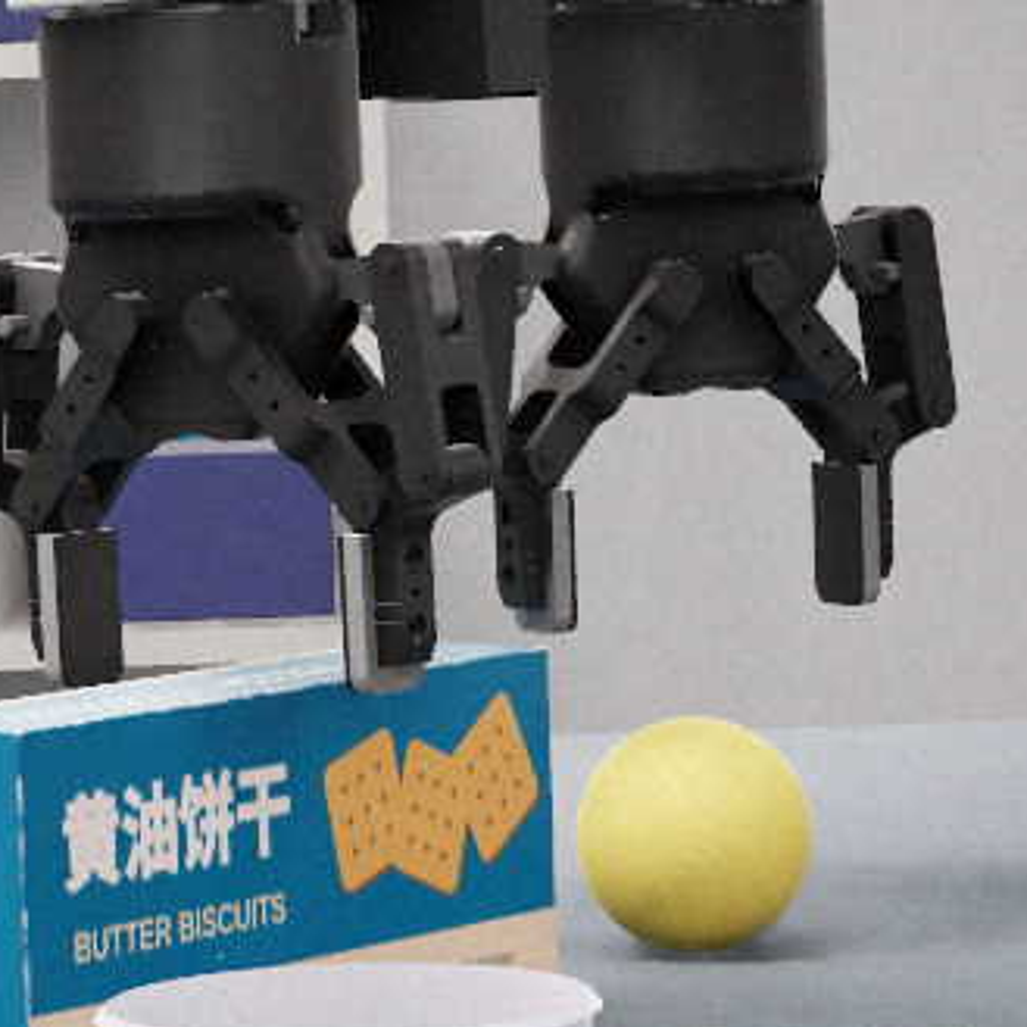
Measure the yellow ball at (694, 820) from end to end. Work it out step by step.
Physical span ≈ 6.1 cm
Opposite edges: (694, 717), (694, 952)
Span in pixels = 952 - 717 = 235 px
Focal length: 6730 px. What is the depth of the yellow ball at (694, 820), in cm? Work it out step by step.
Depth = focal length · physical span / span in pixels = 6730 · 6.1 / 235 = 174.7 cm
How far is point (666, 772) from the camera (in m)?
1.746
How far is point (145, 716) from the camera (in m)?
1.541
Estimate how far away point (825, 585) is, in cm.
179.2
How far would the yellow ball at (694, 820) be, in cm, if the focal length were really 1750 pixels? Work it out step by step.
Depth = focal length · physical span / span in pixels = 1750 · 6.1 / 235 = 45.4 cm
